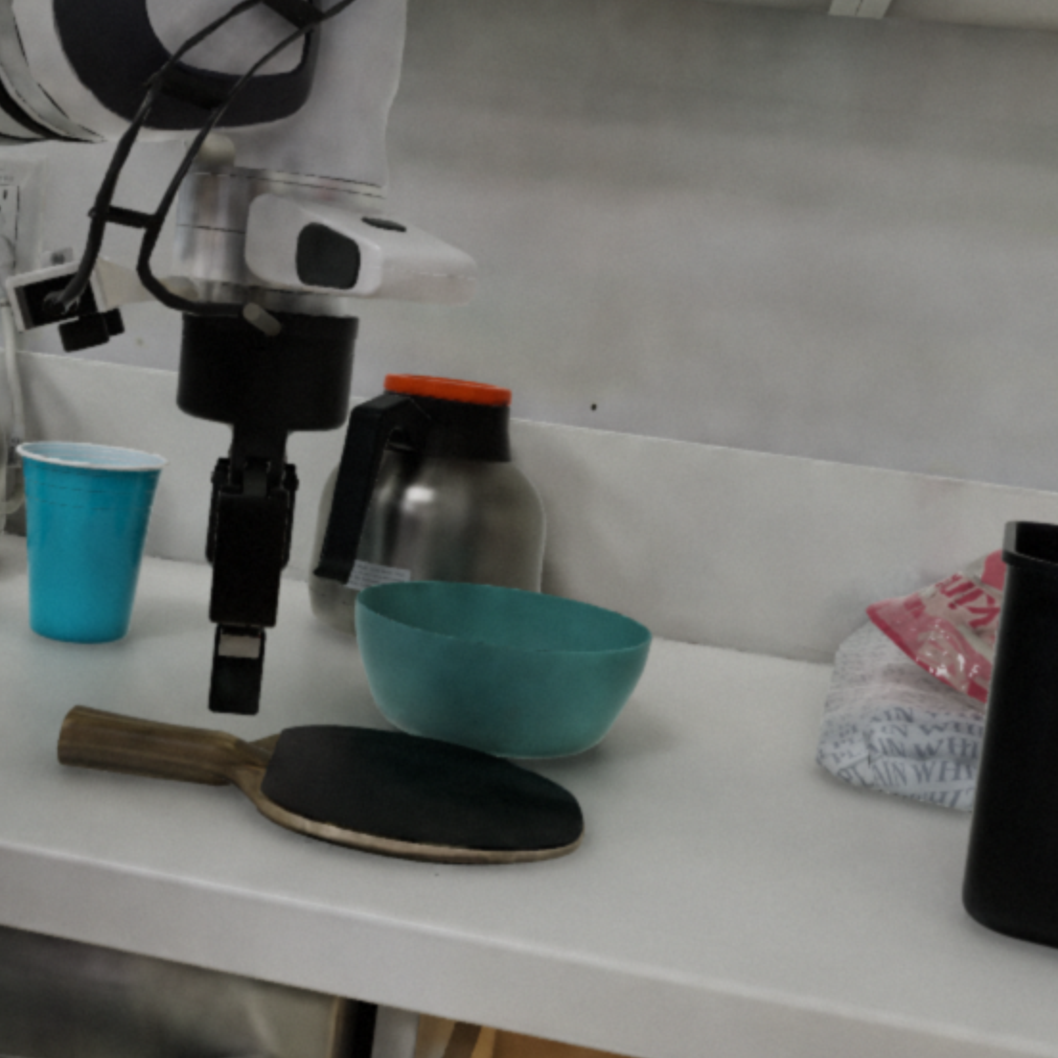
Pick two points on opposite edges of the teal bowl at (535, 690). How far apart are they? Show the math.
True size ~ 15.2 cm
Opposite edges: (358, 647), (632, 693)
Size in pixels = sqrt((632 - 358)**2 + (693 - 647)**2) = 278 px
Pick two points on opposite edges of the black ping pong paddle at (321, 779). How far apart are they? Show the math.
True size ~ 25.2 cm
Opposite edges: (61, 728), (584, 832)
Size in pixels = sqrt((584 - 61)**2 + (832 - 728)**2) = 533 px
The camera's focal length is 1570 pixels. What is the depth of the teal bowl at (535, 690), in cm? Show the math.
Depth = focal length * true size / size in pixels = 1570 * 15.2 / 278 = 85.8 cm
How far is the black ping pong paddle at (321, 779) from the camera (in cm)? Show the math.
Depth = focal length * true size / size in pixels = 1570 * 25.2 / 533 = 74.2 cm
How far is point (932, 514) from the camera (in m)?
1.155
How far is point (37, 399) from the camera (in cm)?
128.6
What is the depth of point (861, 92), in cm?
114.2
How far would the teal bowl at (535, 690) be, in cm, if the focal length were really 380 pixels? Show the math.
Depth = focal length * true size / size in pixels = 380 * 15.2 / 278 = 20.8 cm
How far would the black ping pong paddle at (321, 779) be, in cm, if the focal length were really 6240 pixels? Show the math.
Depth = focal length * true size / size in pixels = 6240 * 25.2 / 533 = 295.0 cm
